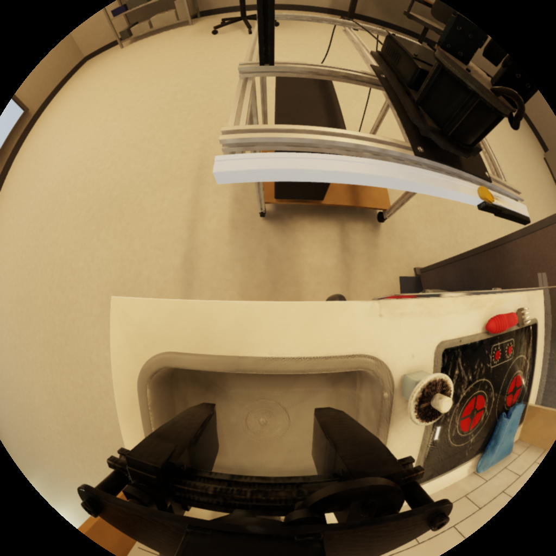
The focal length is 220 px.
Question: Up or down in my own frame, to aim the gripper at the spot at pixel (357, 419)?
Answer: down

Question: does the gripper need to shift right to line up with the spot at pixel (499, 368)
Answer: yep

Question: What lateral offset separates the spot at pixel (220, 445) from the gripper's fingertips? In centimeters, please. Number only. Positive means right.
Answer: -6.7

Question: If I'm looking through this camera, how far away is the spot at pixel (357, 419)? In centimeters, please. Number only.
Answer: 21.8

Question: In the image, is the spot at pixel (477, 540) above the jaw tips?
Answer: nope

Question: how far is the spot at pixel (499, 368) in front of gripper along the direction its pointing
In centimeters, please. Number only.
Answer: 9.0

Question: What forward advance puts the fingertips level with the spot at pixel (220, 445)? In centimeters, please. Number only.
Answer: 15.1

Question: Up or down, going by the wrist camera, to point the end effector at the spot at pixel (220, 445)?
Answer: down

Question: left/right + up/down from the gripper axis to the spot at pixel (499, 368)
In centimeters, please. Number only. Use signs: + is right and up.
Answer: (+29.7, -3.8)

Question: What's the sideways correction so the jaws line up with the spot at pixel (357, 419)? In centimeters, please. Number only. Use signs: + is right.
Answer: +10.1

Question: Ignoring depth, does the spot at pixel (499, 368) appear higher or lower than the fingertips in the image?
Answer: higher

